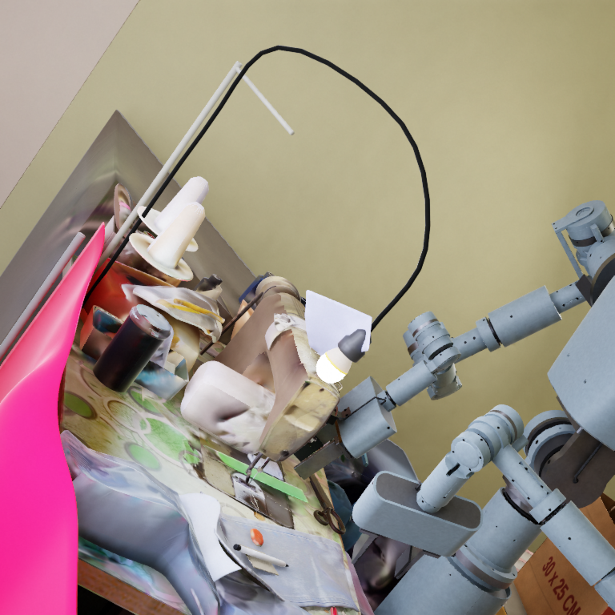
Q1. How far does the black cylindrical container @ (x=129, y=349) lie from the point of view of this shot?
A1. 2.52m

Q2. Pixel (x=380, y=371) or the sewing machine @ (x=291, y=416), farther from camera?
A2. pixel (x=380, y=371)

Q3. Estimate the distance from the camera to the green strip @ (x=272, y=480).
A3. 2.64m

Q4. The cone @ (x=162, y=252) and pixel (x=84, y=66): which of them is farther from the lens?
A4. pixel (x=84, y=66)

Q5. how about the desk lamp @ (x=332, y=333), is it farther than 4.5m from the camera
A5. no

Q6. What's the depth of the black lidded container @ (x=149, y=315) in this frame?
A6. 2.53m

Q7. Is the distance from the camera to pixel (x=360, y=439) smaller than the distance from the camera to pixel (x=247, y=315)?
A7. yes

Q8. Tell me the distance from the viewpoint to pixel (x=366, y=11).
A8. 3.42m

